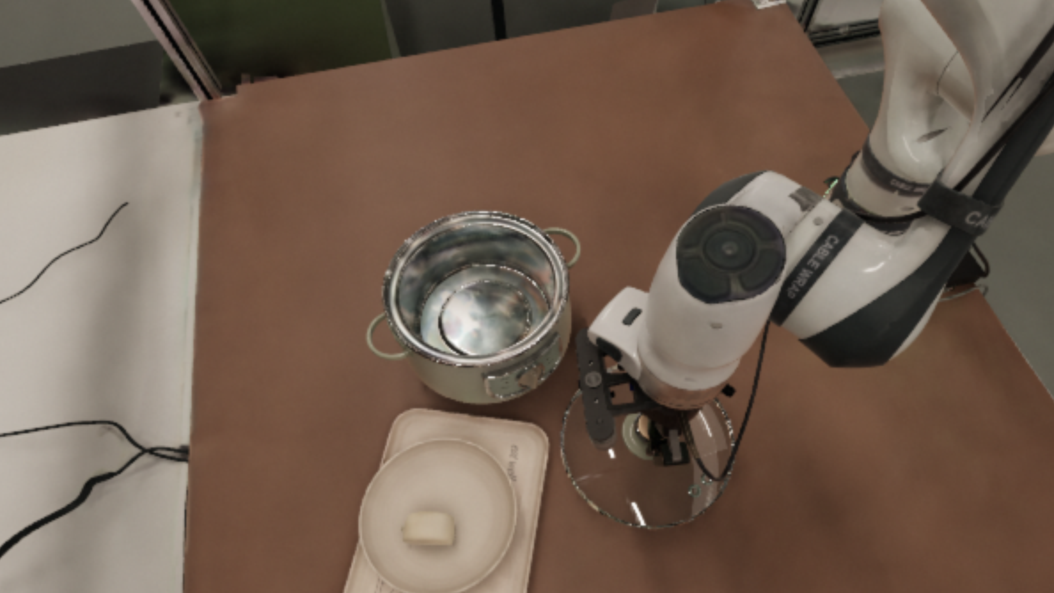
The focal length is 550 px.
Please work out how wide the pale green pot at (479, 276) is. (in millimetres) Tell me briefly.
The estimated width of the pale green pot at (479, 276) is 258 mm.

